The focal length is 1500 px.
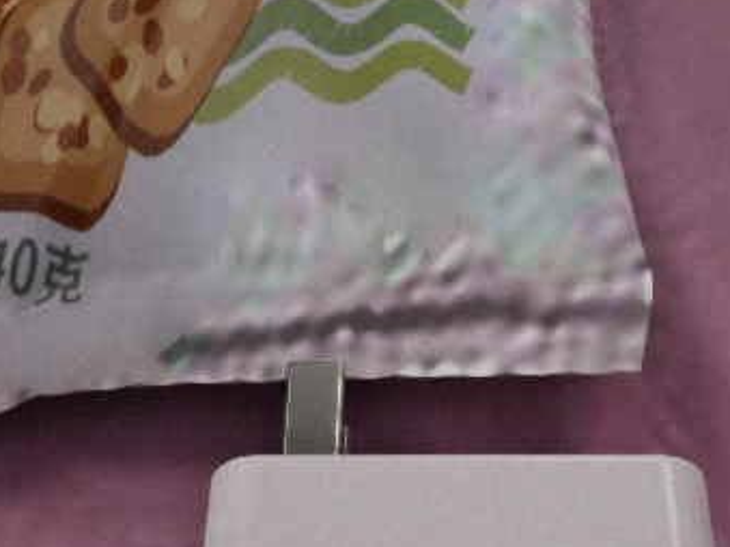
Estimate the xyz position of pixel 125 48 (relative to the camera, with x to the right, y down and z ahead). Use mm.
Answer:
(-31, -29, 192)

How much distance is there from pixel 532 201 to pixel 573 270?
11 mm

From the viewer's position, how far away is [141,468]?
18.4 centimetres

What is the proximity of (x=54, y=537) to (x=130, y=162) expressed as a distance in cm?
4.6

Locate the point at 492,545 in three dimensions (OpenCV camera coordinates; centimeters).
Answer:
(1.2, 2.6, 14.4)

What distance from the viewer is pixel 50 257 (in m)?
0.186

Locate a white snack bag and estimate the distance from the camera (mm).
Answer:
(145, 33), 193 mm

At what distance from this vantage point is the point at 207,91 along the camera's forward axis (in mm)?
190

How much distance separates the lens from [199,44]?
19.2 centimetres

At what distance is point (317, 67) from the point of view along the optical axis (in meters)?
0.189

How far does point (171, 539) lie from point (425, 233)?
4.6 centimetres

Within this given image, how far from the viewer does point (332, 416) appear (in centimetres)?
16.1

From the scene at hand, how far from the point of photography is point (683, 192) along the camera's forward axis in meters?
0.208

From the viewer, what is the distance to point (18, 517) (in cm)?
18.0

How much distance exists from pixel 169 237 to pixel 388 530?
0.183 ft
